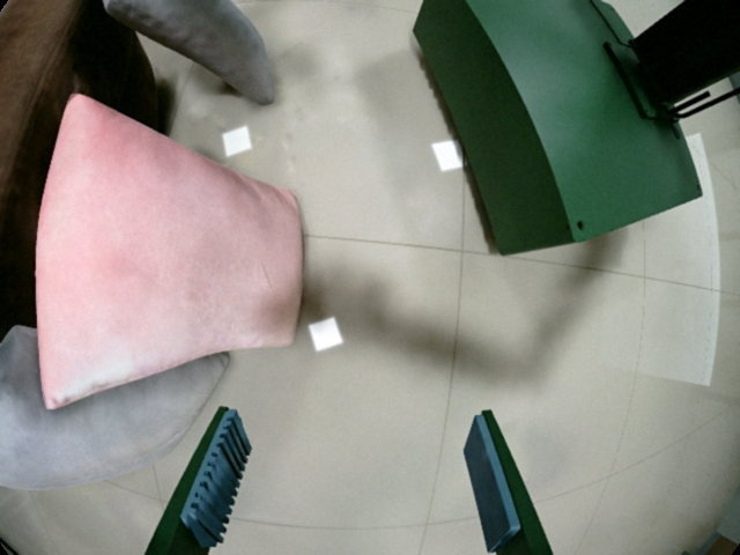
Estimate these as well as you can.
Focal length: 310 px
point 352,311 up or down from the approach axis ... down
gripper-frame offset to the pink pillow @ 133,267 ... 19.4 cm to the left, then 1.9 cm up, then 12.7 cm forward
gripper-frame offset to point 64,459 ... 31.6 cm to the left, then 15.1 cm down, then 1.3 cm forward
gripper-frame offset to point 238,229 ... 14.0 cm to the left, then 1.5 cm up, then 24.9 cm forward
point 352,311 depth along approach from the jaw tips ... 39.5 cm
